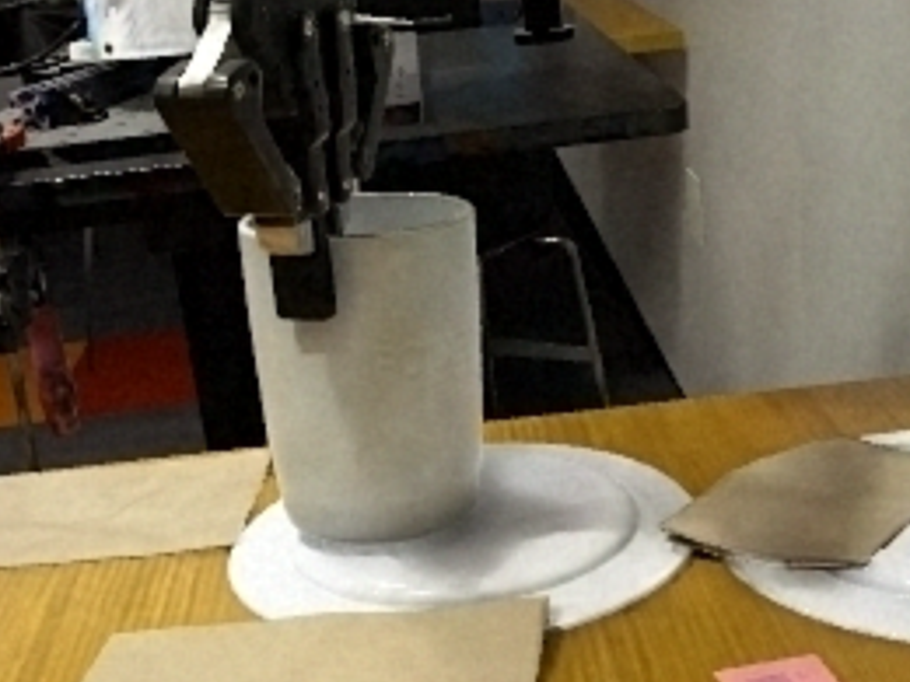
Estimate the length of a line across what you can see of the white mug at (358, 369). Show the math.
Physical span ≈ 8.3 cm
Edges: (259, 375), (478, 363)
Span in the image = sqrt((478 - 259)^2 + (375 - 363)^2) = 219 px
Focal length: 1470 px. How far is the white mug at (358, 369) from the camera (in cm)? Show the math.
Distance = focal length * physical span / span in the image = 1470 * 8.3 / 219 = 55.7 cm
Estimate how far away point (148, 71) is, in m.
1.09
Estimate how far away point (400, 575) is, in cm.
54.3
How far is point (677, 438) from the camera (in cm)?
67.2
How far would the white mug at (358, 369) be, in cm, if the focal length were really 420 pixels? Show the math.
Distance = focal length * physical span / span in the image = 420 * 8.3 / 219 = 15.9 cm
